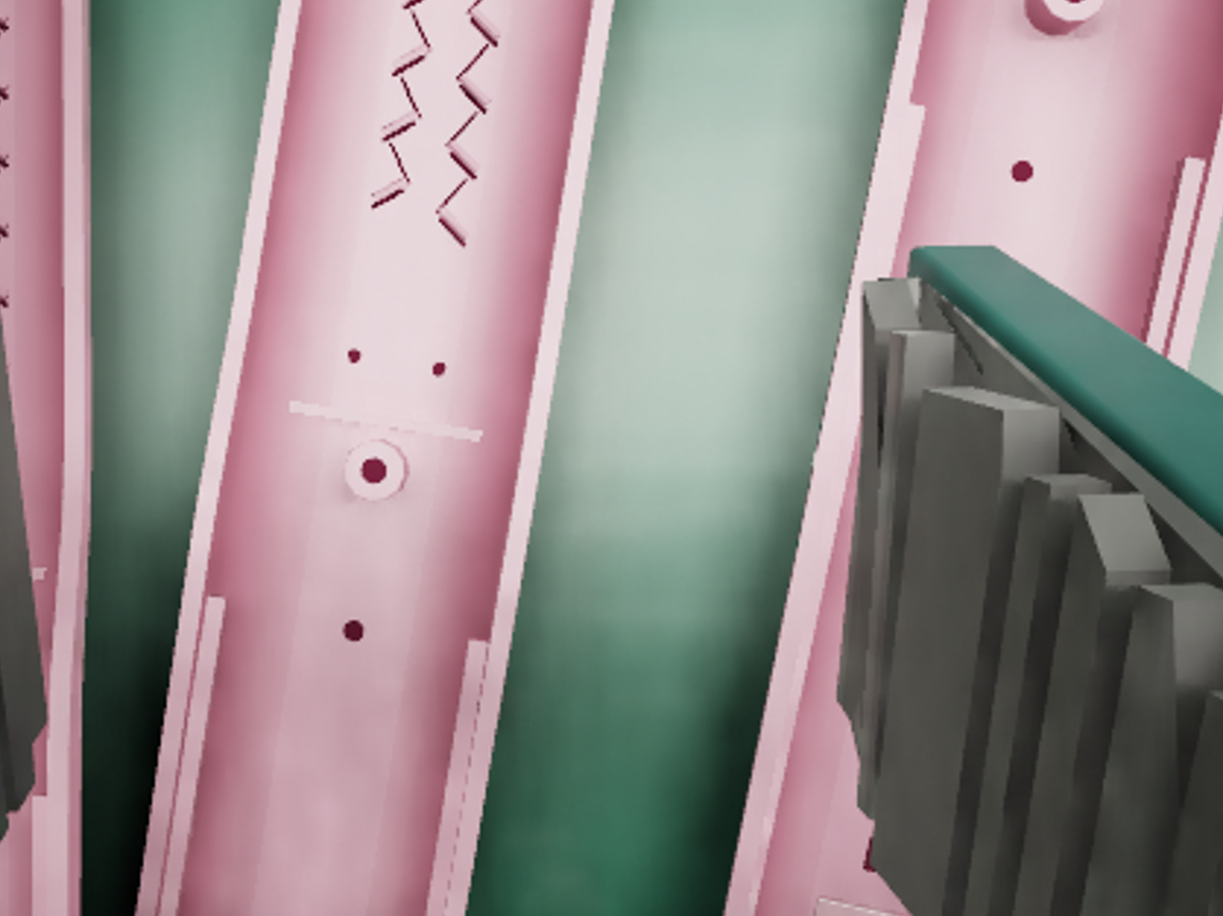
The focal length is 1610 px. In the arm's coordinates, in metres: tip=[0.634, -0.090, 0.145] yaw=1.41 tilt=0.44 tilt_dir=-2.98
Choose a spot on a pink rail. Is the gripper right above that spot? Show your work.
Pink rail: at (408, 592)
Going straight down, the gripper lands at: (514, 486)
Gap right in the picture ≈ -0.011 m
Gap up in the picture ≈ -0.009 m
Picture right, in the arm's axes = (cos(yaw), sin(yaw)) = (cos(1.41), sin(1.41)) = (0.160, 0.987)
Picture up, in the arm's axes = (-sin(yaw), cos(yaw)) = (-0.987, 0.160)
Move = gap right · picture right + gap up · picture up = -0.011 · (0.160, 0.987) + (-0.009) · (-0.987, 0.160) = (0.007, -0.012) m
New position = tip + move = (0.634, -0.090) + (0.007, -0.012) = (0.641, -0.102) m
Distance to move = √(0.007² + (-0.012)²) = 0.014 m
Lined up (within 0.02 m)? 0.014 < 0.02, so yes
